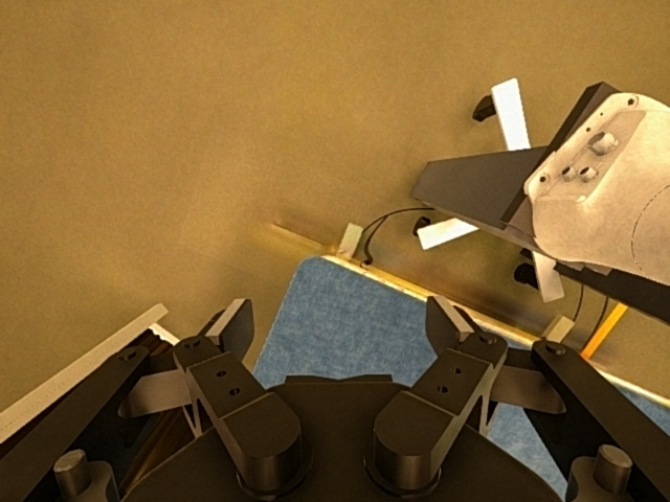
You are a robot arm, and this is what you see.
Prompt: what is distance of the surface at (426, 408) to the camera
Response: 2.5 inches

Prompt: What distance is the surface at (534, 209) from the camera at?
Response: 16.4 inches

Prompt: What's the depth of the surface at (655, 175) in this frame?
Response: 11.7 inches

